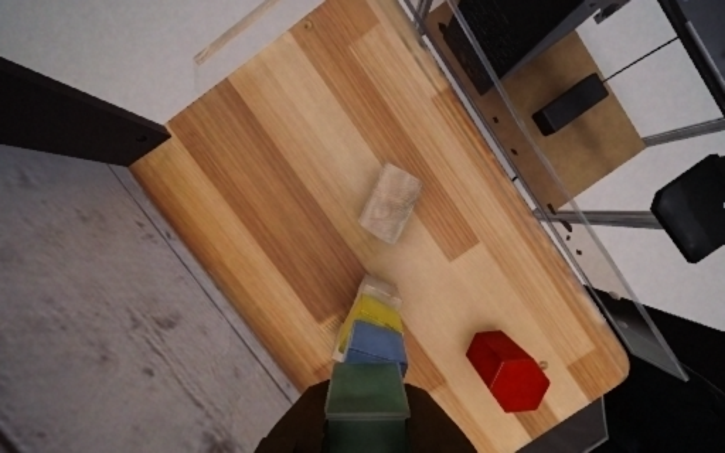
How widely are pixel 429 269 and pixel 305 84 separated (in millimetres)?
178

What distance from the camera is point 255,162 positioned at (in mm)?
187

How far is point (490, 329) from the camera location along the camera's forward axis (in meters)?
0.198

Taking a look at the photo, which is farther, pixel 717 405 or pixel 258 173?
pixel 717 405

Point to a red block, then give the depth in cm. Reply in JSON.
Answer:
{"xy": [524, 391], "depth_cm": 16.0}

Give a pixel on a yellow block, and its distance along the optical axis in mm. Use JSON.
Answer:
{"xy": [363, 313], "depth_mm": 135}

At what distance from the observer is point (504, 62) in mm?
431

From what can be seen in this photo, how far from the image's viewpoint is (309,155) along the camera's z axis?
187 mm

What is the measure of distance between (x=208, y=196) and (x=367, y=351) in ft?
0.560

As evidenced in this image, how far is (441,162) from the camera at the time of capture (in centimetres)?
18.8

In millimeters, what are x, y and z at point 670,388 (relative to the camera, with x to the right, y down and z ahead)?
(352, 185, 269)

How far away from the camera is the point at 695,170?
17.9 centimetres

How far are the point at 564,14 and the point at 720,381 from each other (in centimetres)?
49.1

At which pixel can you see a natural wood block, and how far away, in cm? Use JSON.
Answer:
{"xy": [383, 207], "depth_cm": 16.1}

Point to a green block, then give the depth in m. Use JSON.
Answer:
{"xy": [381, 412], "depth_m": 0.079}

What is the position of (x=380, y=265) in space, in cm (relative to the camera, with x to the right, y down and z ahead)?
(1.5, 3.2, 19.4)

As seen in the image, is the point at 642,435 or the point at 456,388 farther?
the point at 642,435

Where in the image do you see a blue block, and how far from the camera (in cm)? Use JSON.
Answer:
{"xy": [384, 341], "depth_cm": 11.9}

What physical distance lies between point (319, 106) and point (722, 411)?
49.1 centimetres

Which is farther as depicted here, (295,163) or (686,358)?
(686,358)

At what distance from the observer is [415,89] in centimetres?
18.4

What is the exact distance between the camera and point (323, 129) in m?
0.186
